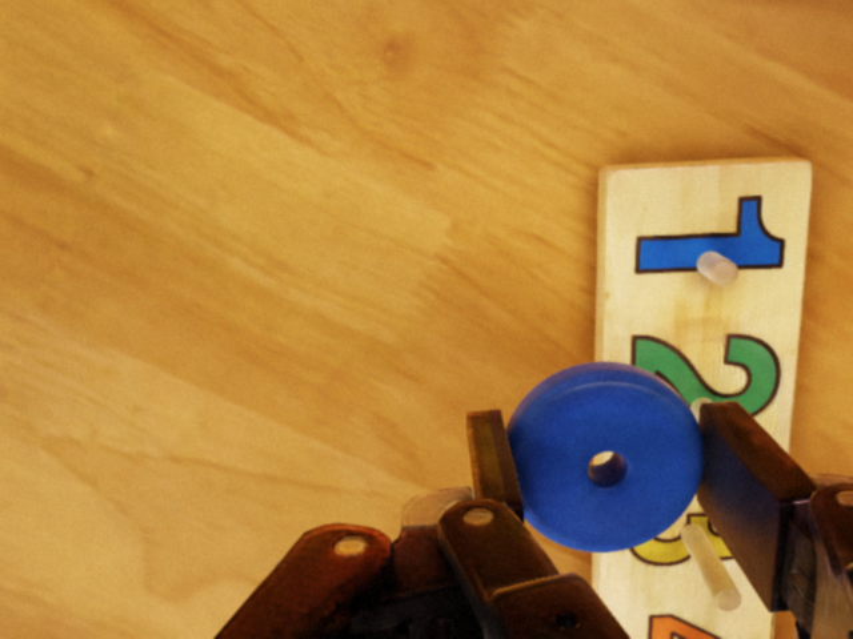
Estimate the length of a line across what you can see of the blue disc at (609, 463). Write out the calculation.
Physical span ≈ 3.8 cm
Edges: (588, 362), (628, 548)
Span in pixels = sqrt((628 - 588)^2 + (548 - 362)^2) = 190 px
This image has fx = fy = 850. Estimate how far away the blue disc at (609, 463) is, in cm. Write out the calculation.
Distance from the camera = focal length * physical span / span in pixels = 850 * 3.8 / 190 = 17.0 cm
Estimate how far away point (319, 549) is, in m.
0.115
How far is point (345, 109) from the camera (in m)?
0.222
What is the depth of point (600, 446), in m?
0.158
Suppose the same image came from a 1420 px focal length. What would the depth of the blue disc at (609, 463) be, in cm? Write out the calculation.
Distance from the camera = focal length * physical span / span in pixels = 1420 * 3.8 / 190 = 28.4 cm
